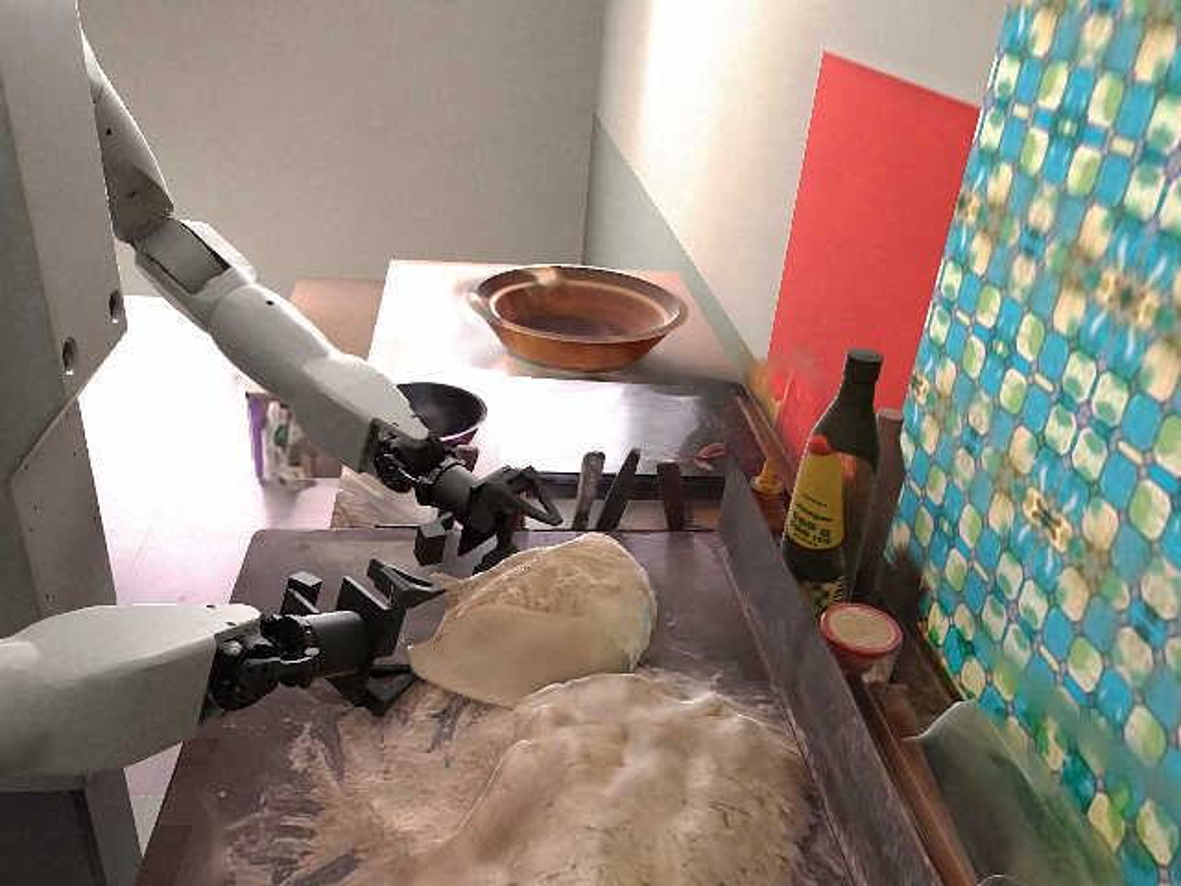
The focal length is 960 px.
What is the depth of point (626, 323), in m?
1.810
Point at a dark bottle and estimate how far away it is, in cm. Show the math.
Location: (823, 552)
Endpoints: (793, 492), (870, 509)
Apparent size = sqrt((870 - 793)^2 + (509 - 492)^2) = 79 px
True size ≈ 7.6 cm
Distance = focal length * true size / apparent size = 960 * 7.6 / 79 = 92.4 cm
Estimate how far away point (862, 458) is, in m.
0.909
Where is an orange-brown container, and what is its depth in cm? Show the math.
Location: (530, 325)
Endpoints: (483, 317), (688, 317)
Apparent size = 688 - 483 = 205 px
True size ≈ 35.5 cm
Distance = focal length * true size / apparent size = 960 * 35.5 / 205 = 166.2 cm
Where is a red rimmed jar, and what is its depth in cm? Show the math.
Location: (870, 643)
Endpoints: (825, 613), (893, 664)
Apparent size = sqrt((893 - 825)^2 + (664 - 613)^2) = 85 px
True size ≈ 7.4 cm
Distance = focal length * true size / apparent size = 960 * 7.4 / 85 = 83.6 cm
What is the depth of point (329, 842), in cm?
79.1
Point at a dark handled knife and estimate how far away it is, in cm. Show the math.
Location: (624, 486)
Endpoints: (600, 531), (640, 458)
Apparent size = sqrt((640 - 600)^2 + (531 - 458)^2) = 83 px
True size ≈ 10.7 cm
Distance = focal length * true size / apparent size = 960 * 10.7 / 83 = 123.8 cm
